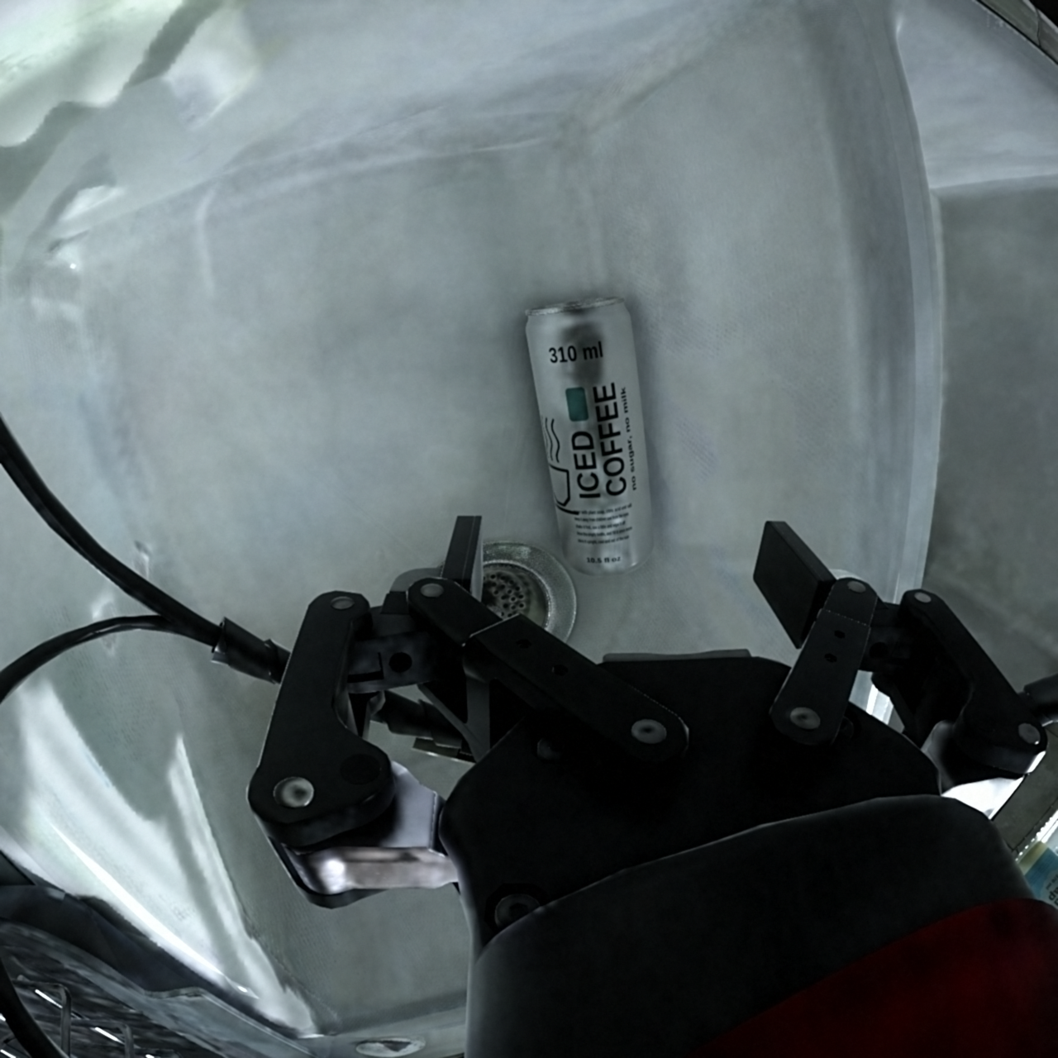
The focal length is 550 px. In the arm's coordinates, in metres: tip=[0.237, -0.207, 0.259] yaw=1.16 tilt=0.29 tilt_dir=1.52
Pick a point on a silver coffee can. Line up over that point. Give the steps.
Silver coffee can: at (588, 371)
Spot straight below the gripper: (495, 432)
Error right in the picture ≈ 0.034 m
Error up in the picture ≈ 0.041 m
Picture right, in the arm's axes = (cos(yaw), sin(yaw)) = (cos(1.16), sin(1.16)) = (0.399, 0.917)
Picture up, in the arm's axes = (-sin(yaw), cos(yaw)) = (-0.917, 0.399)
Move = error right × picture right + error up × picture up = 0.034 × (0.399, 0.917) + 0.041 × (-0.917, 0.399) = (-0.024, 0.048) m
Goal = tip + move = (0.237, -0.207) + (-0.024, 0.048) = (0.213, -0.159) m
Distance to move = √((-0.024)² + 0.048²) = 0.054 m
Lined up to begin with (within 0.02 m)? 0.054 ≥ 0.02, so no
